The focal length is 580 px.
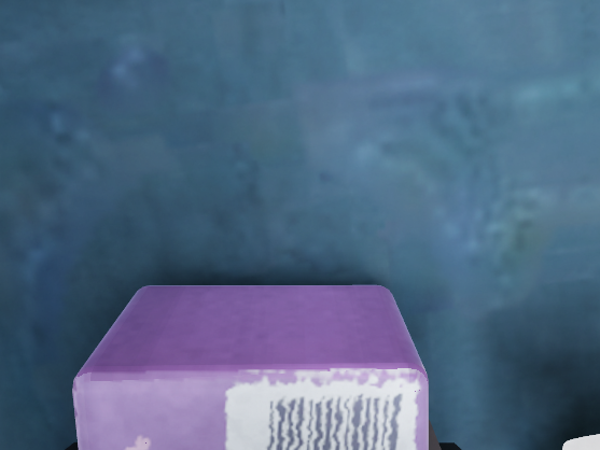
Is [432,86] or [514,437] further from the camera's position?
[514,437]

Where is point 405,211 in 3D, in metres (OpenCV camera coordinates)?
(0.026, -0.003, 0.147)

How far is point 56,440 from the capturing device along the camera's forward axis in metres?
0.163

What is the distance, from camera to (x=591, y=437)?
11.1 cm

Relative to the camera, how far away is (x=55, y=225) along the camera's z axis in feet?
0.482

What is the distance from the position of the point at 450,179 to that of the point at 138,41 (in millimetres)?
81

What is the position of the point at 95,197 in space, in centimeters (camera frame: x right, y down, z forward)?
(-5.1, -0.7, 14.5)

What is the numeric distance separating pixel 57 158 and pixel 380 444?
0.100 meters

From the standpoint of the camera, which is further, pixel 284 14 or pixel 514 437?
pixel 514 437

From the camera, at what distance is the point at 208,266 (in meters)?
0.150

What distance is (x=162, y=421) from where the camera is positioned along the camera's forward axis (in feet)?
0.343

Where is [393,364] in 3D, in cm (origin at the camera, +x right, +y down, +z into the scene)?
(1.7, 2.5, 10.6)

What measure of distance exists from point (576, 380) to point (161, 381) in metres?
0.115

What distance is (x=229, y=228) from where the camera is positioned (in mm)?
147

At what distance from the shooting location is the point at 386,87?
13.9 centimetres

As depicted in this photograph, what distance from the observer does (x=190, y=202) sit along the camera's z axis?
0.477ft

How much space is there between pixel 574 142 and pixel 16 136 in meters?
0.135

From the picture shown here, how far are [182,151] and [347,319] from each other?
5.7 cm

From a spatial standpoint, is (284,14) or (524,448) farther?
(524,448)

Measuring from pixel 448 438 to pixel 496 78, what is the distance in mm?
98

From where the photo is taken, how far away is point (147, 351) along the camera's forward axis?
4.35 inches
